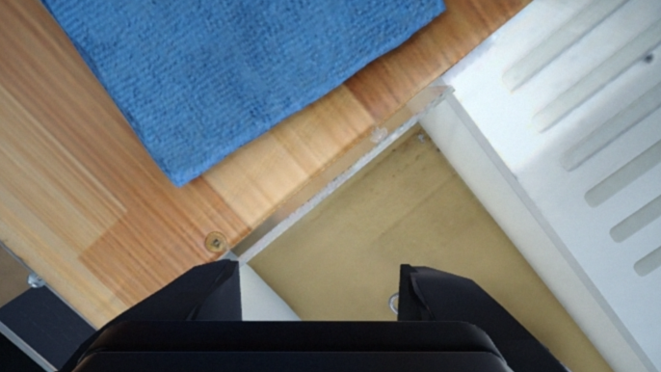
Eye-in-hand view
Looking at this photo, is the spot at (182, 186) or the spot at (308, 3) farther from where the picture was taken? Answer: Looks like the spot at (182, 186).
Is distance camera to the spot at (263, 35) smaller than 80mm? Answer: no
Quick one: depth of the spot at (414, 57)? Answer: The depth is 125mm.
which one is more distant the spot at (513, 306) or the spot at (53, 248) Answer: The spot at (513, 306) is deeper.
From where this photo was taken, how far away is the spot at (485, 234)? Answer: I'd estimate 249mm.
